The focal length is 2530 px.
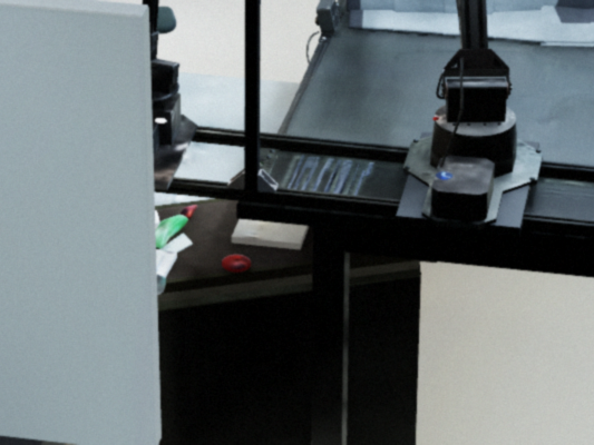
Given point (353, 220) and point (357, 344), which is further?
point (357, 344)

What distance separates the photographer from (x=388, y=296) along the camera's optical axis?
402.2cm

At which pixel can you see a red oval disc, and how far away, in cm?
(241,261), 395.0 cm

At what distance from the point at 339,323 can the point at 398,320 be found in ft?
0.531

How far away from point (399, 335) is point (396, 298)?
0.071m

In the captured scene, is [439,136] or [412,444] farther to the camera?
[412,444]

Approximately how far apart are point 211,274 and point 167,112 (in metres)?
0.263

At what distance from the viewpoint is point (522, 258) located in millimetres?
3815

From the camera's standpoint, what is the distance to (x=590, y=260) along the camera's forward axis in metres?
3.795

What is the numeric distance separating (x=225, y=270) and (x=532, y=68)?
657 millimetres

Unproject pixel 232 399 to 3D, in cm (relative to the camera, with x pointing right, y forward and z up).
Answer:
(-10.3, 404.4, -28.4)

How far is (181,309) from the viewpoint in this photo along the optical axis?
3.936m

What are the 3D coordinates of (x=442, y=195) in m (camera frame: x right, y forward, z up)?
(0.213, 3.692, 0.040)

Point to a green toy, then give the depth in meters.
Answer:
[164, 234], 4.011 meters

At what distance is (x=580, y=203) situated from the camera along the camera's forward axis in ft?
12.549

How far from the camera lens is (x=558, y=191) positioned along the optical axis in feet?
12.646

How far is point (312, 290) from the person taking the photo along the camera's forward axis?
3.901 meters

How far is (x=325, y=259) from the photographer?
3.868 meters
